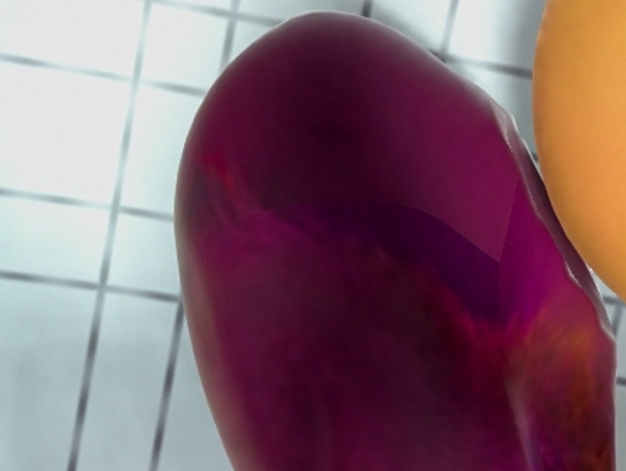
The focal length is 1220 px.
The distance from the camera to the sweet potato at pixel 373,339 is 13.5 centimeters.
In this photo, of the spot at pixel 330,468 and the spot at pixel 133,163, the one closer to the camera is the spot at pixel 330,468.
Between the spot at pixel 429,25 and the spot at pixel 546,164, the greater distance from the camera belongs to the spot at pixel 429,25.
The direct distance between the spot at pixel 223,428 and the sweet potato at pixel 373,339 works out to 2.8 centimeters.
The spot at pixel 243,138 is at a depth of 14.2 centimeters.
The picture puts the spot at pixel 223,428 at a depth of 15.3 centimeters.
